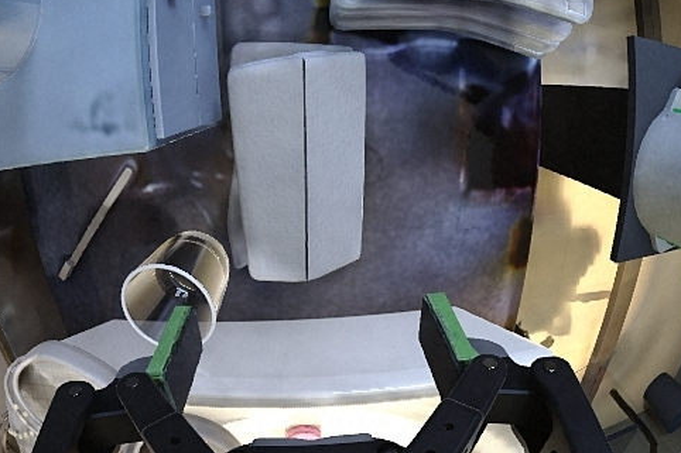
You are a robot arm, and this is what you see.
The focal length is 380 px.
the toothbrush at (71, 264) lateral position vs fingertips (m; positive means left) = +0.236
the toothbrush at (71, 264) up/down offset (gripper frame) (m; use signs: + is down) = +0.077
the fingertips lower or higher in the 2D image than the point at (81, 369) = higher
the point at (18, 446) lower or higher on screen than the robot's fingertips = lower
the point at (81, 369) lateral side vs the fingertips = left
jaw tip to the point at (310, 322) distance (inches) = 7.9
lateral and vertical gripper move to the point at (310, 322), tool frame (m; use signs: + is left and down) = (-0.004, +0.129)
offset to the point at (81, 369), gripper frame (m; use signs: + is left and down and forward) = (+0.139, +0.067, +0.014)
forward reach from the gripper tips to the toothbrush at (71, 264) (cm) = 16.1
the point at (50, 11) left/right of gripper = left
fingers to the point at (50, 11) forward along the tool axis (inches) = 1.7
